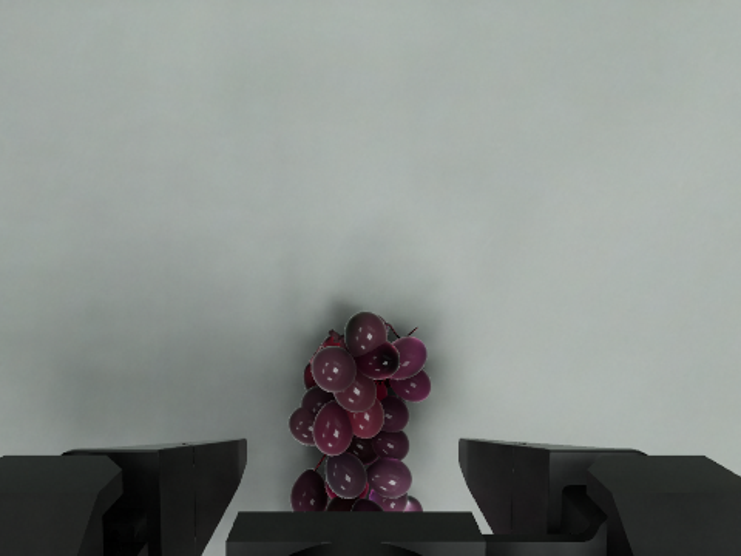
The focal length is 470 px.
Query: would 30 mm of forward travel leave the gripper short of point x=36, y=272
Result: no
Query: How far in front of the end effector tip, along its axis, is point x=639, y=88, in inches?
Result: about 1.5 in
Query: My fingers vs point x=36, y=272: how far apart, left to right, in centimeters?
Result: left: 13.8 cm
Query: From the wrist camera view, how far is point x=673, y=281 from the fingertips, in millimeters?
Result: about 190 mm
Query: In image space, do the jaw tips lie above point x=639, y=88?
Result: no
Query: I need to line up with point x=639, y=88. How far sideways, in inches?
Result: right: 5.3 in
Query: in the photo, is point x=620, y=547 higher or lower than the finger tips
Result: lower
